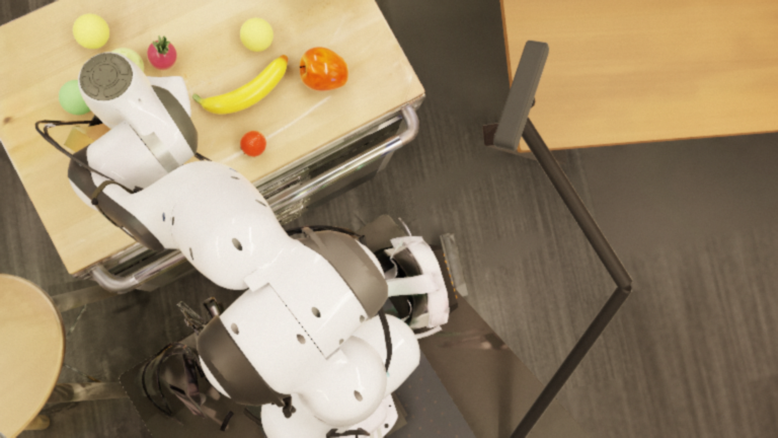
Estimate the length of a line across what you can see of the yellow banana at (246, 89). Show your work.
Physical size ~ 15.6 cm
Edges: (204, 108), (284, 72)
Size in pixels = sqrt((284 - 204)**2 + (108 - 72)**2) = 88 px
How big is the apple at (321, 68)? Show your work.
Physical size ~ 8.7 cm
Edges: (299, 68), (348, 68)
Size in pixels = 348 - 299 = 49 px
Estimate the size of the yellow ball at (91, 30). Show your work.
Physical size ~ 5.8 cm
Edges: (91, 14), (91, 48)
Size in pixels = 48 - 14 = 34 px
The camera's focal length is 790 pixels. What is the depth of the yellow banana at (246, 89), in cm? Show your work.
Depth = focal length * physical size / size in pixels = 790 * 15.6 / 88 = 140.0 cm
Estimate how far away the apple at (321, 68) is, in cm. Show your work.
Depth = focal length * physical size / size in pixels = 790 * 8.7 / 49 = 140.3 cm
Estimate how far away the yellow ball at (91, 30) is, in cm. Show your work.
Depth = focal length * physical size / size in pixels = 790 * 5.8 / 34 = 134.8 cm
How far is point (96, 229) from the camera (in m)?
1.369
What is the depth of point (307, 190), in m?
1.438
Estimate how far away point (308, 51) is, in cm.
138.5
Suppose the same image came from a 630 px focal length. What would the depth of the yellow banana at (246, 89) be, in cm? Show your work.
Depth = focal length * physical size / size in pixels = 630 * 15.6 / 88 = 111.7 cm
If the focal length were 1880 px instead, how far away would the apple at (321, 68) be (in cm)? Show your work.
Depth = focal length * physical size / size in pixels = 1880 * 8.7 / 49 = 333.8 cm
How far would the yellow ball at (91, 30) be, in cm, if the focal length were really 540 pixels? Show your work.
Depth = focal length * physical size / size in pixels = 540 * 5.8 / 34 = 92.1 cm
